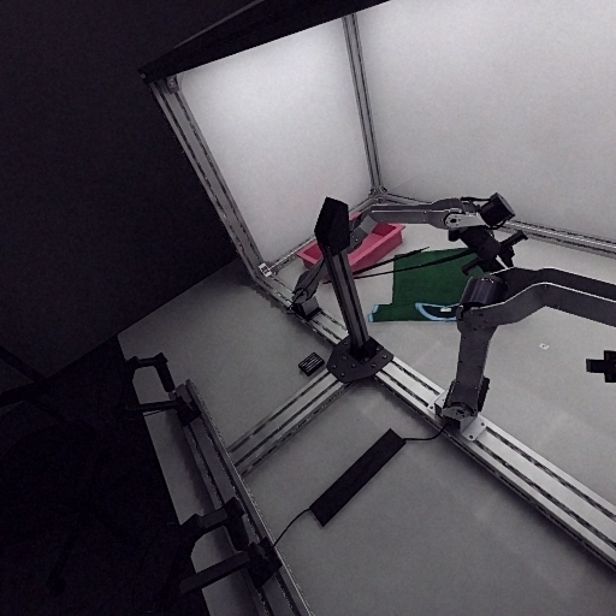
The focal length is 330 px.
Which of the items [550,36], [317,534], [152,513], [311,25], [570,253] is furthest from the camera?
[152,513]

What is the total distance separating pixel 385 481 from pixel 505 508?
22.9cm

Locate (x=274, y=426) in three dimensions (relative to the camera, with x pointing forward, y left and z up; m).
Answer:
(0.864, 0.087, -0.310)

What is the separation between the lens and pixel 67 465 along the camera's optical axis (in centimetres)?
137.2

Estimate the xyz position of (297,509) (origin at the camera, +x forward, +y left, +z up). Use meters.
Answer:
(0.740, 0.023, -0.452)

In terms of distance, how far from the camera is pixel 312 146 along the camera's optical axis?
1.36 meters

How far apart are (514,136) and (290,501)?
4.014 ft

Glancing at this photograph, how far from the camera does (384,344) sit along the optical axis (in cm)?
100.1

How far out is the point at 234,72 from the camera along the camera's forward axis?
108.8 cm

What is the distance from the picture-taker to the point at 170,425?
1.02 m

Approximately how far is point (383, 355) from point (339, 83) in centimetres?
110.9

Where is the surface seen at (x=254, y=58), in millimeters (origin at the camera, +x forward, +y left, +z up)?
(1106, 179, 837)

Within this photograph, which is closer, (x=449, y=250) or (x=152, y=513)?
(x=449, y=250)

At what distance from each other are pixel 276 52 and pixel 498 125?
781mm

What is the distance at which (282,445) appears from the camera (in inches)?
33.78

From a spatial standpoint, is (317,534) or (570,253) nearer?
(317,534)

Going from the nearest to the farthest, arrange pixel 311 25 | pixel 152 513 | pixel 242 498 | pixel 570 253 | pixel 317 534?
pixel 311 25 < pixel 317 534 < pixel 242 498 < pixel 570 253 < pixel 152 513

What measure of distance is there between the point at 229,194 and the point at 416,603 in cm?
121.6

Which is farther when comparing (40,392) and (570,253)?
(40,392)

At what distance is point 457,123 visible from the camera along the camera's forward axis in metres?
1.15

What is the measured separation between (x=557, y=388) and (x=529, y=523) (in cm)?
31.3

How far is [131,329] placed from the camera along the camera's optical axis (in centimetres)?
149.1

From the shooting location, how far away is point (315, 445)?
2.740 ft
